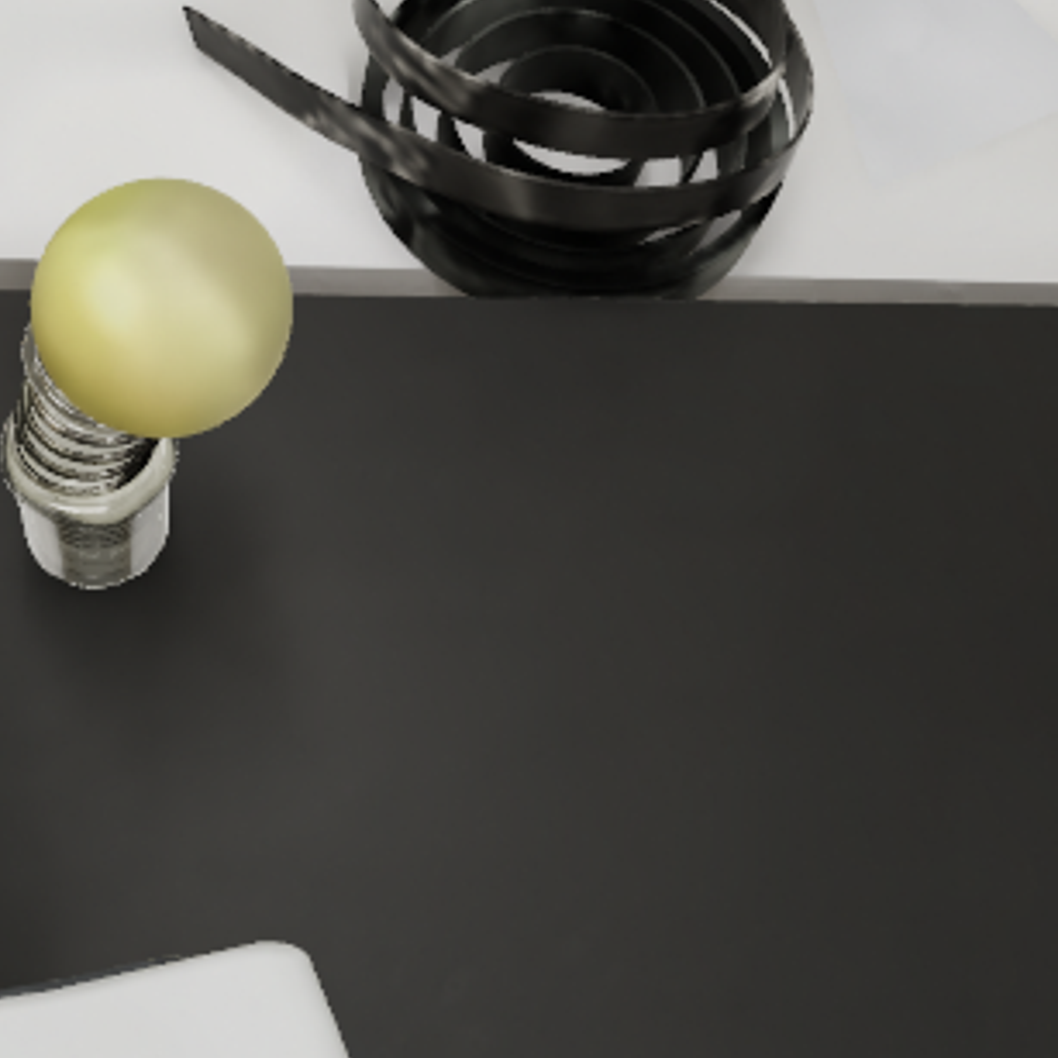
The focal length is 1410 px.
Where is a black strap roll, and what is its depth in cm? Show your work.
Location: (618, 46)
Opposite edges: (266, 99), (812, 99)
Apparent size = 812 - 266 = 546 px
Real size ~ 25.4 cm
Distance from the camera = focal length * real size / apparent size = 1410 * 25.4 / 546 = 65.6 cm
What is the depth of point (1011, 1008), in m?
0.48
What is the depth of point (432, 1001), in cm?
45.6
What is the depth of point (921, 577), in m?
0.56
